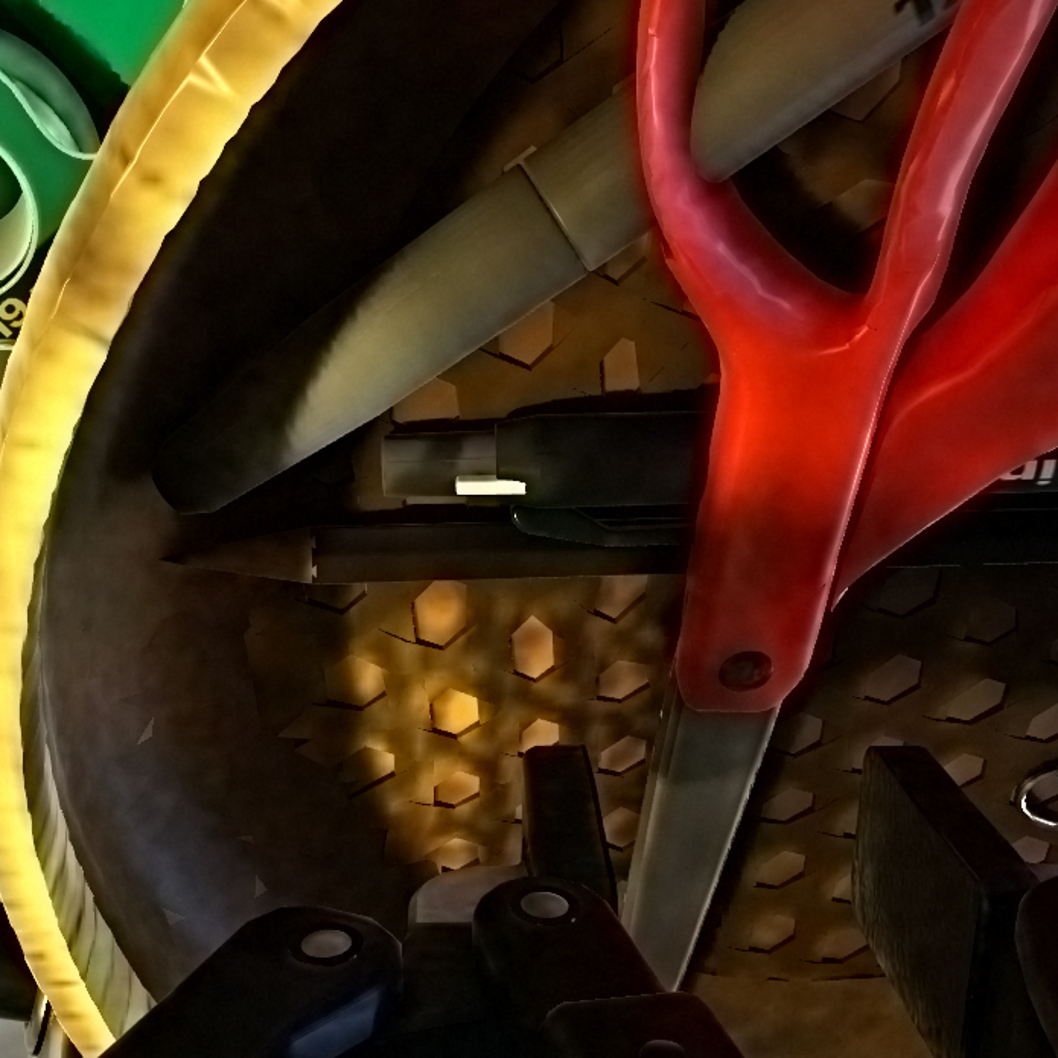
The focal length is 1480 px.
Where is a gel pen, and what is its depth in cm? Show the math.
Position in the image: (541, 457)
Endpoints: (382, 484), (707, 477)
Apparent size = sqrt((707 - 382)**2 + (484 - 477)**2) = 325 px
True size ~ 3.7 cm
Depth = focal length * true size / apparent size = 1480 * 3.7 / 325 = 16.8 cm
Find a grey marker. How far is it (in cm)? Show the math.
Position in the image: (320, 367)
Endpoints: (381, 263), (453, 364)
Apparent size = sqrt((453 - 381)**2 + (364 - 263)**2) = 124 px
True size ~ 1.2 cm
Depth = focal length * true size / apparent size = 1480 * 1.2 / 124 = 14.3 cm
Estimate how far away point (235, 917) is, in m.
0.208
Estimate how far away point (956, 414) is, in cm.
15.4
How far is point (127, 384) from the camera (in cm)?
15.2
